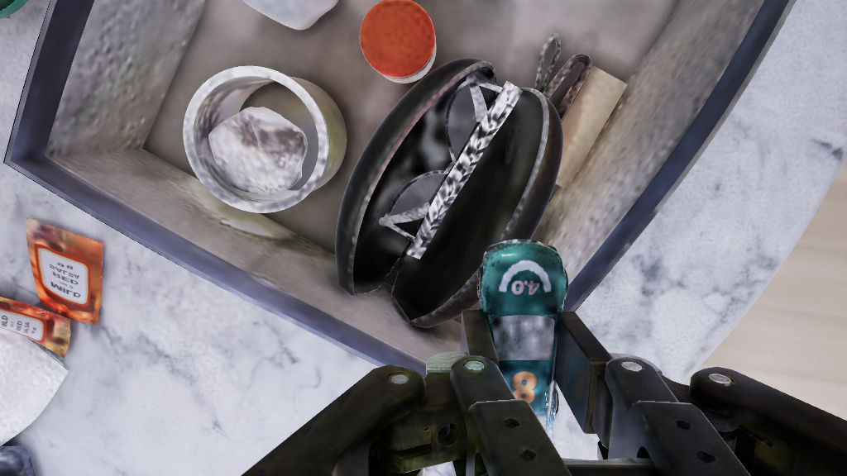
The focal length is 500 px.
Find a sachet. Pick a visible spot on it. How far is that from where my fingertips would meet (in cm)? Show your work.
Where the fingertips would meet: pixel (515, 337), depth ≈ 16.8 cm
Sachet: pixel (41, 323), depth ≈ 37.2 cm
Forward = object depth - fingertip depth = 37.2 - 16.8 = 20.4 cm
Right of the fingertips ≈ -31.2 cm
Down from the fingertips ≈ 3.0 cm
Straight-line distance = sqrt(forward^2 + right^2 + down^2) = sqrt(20.4^2 + (-31.2)^2 + 3.0^2) = 37.4 cm
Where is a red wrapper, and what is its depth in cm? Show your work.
Position in the image: (72, 268)
Edges: (32, 271), (102, 271)
Size in pixels = 102 - 32 = 70 px
Physical size ≈ 5.1 cm
Depth = focal length * physical size / size in pixels = 500 * 5.1 / 70 = 36.4 cm
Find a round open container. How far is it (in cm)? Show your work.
Position in the image: (272, 156)
Edges: (184, 116), (340, 166)
Size in pixels = sqrt((340 - 184)^2 + (166 - 116)^2) = 164 px
Physical size ≈ 9.5 cm
Depth = focal length * physical size / size in pixels = 500 * 9.5 / 164 = 29.0 cm
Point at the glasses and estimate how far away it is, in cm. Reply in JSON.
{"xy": [470, 104], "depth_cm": 31.4}
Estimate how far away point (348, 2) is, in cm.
32.6
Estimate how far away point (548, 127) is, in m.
0.28
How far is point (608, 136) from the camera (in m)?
0.32
